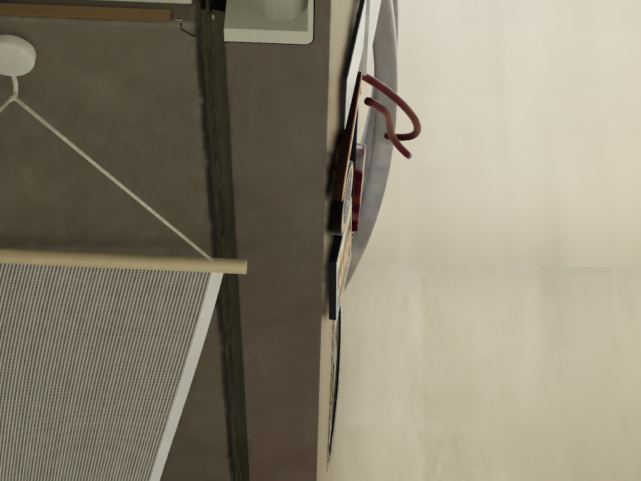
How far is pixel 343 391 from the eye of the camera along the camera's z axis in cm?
278.5

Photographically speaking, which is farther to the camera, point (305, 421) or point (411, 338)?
point (411, 338)

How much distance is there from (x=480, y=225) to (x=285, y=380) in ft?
5.558

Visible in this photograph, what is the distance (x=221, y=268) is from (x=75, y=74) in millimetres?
220

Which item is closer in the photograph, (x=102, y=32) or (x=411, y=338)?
(x=102, y=32)

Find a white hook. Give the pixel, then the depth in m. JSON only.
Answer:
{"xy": [18, 55], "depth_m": 0.981}

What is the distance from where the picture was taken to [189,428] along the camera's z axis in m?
1.431

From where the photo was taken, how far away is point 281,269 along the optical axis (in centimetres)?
119.6

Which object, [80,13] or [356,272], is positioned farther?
[356,272]

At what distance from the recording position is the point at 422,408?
276.8 centimetres

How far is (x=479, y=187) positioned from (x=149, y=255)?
6.368 ft

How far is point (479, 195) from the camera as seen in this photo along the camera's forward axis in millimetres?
3041

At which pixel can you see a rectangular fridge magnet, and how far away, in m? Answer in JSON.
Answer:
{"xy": [337, 281], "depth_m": 1.249}

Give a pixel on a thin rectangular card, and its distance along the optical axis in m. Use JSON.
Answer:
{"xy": [357, 49], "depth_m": 1.120}

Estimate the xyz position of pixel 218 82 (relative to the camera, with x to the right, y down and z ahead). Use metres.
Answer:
(-0.069, -0.107, 1.042)

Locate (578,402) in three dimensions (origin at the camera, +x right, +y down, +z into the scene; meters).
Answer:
(0.465, 0.292, 2.782)

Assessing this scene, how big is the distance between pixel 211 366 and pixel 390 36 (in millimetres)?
411

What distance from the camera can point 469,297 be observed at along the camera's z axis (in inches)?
114.36

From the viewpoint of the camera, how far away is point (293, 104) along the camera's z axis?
102.5 cm

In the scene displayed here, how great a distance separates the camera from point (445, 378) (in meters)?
2.804
